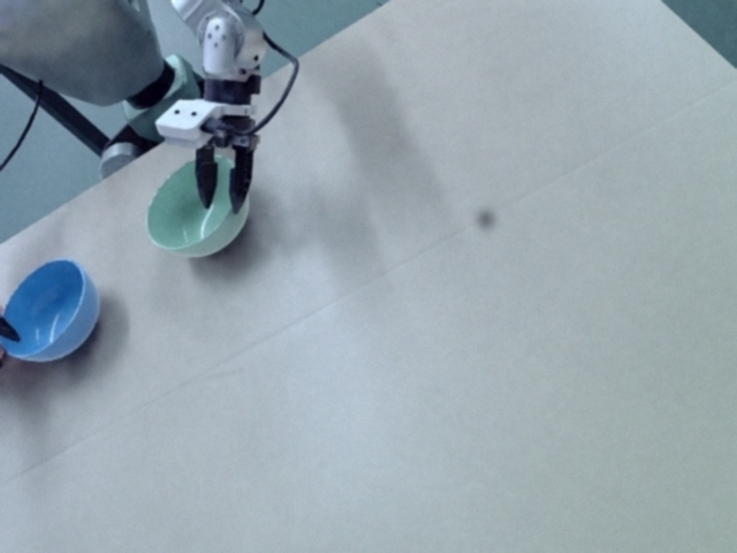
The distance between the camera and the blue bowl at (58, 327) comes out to 877 mm.
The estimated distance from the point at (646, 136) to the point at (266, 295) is 427 mm.
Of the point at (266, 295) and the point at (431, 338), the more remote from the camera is the point at (266, 295).
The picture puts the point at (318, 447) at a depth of 647 mm.
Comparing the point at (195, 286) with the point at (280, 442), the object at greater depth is the point at (195, 286).
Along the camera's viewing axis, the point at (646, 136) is 661 mm out.
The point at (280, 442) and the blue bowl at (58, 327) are 389 mm apart.
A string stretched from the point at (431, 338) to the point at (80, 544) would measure 424 mm.
